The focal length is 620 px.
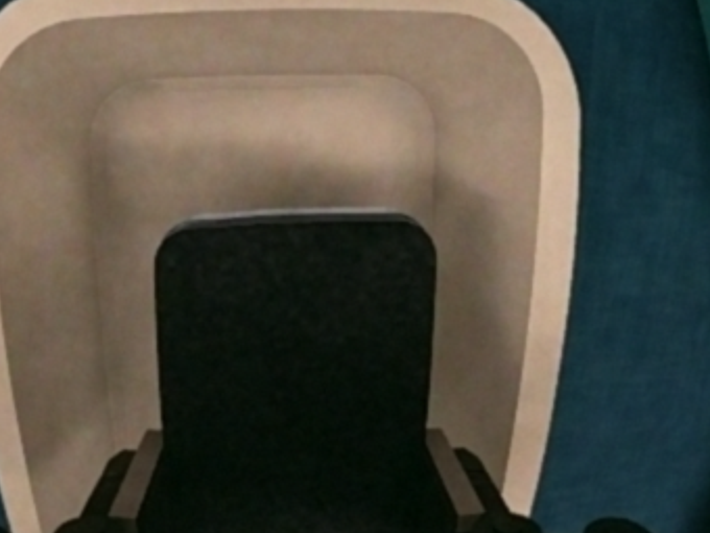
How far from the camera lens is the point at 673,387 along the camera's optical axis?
0.198m

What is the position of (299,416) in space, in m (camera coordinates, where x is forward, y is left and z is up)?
(0.119, 0.011, -0.030)

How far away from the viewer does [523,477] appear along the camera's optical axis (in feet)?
0.459

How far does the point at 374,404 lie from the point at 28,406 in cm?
7.6

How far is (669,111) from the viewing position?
0.171 metres

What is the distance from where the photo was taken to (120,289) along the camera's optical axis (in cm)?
15.6

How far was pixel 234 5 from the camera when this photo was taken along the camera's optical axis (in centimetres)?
10.3

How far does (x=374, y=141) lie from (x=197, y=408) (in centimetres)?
8.1

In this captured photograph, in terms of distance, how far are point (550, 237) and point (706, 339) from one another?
0.381 ft

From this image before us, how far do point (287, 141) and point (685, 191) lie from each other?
12.8 centimetres

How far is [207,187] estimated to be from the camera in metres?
0.153

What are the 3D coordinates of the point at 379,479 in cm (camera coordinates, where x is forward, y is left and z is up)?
(12.4, -0.6, -4.5)

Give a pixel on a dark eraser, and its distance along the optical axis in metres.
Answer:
[349, 289], 0.115 metres

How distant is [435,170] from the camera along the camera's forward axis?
15.8 centimetres

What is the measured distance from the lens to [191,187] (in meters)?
0.152
